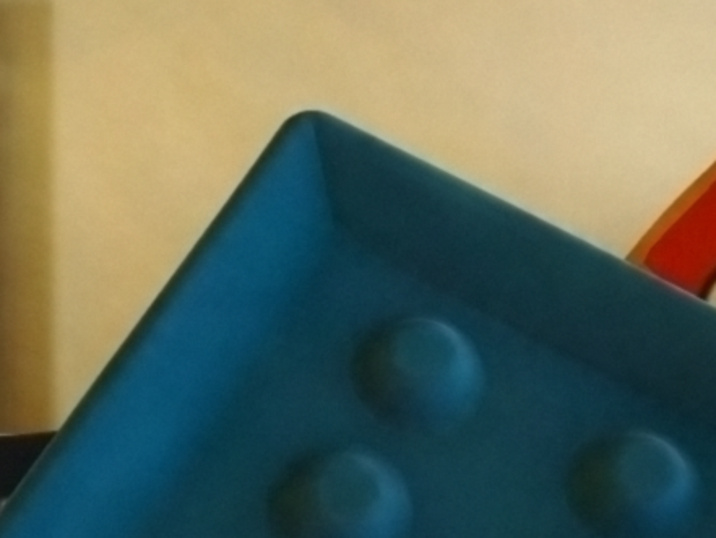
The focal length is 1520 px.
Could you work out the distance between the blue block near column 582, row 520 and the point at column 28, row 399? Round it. 16 centimetres
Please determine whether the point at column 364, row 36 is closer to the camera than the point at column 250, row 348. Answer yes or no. No
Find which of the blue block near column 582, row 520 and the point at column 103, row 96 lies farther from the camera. The point at column 103, row 96
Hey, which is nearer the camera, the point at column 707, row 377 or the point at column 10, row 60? The point at column 707, row 377
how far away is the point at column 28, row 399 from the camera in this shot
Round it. 25 centimetres
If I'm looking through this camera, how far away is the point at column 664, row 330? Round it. 11 centimetres
